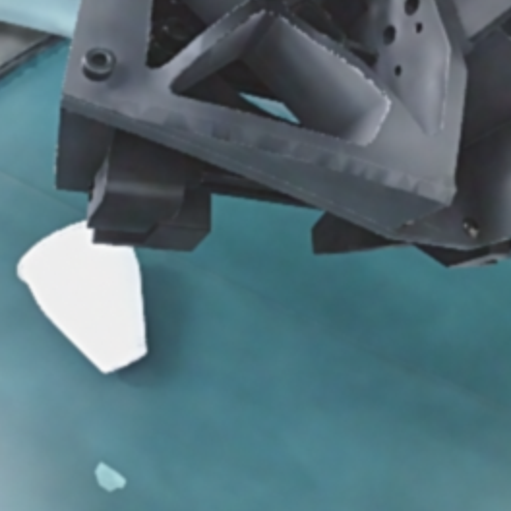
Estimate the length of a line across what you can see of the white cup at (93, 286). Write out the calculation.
True size ≈ 8.4 cm
Edges: (48, 237), (145, 341)
Size in pixels = √((145 − 48)² + (341 − 237)²) = 142 px
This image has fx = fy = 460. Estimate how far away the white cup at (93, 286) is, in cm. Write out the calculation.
Depth = focal length × true size / size in pixels = 460 × 8.4 / 142 = 27.2 cm
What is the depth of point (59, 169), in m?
0.086
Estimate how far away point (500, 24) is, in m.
0.055
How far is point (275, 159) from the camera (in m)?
0.069
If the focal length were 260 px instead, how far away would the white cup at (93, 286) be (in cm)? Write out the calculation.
Depth = focal length × true size / size in pixels = 260 × 8.4 / 142 = 15.4 cm
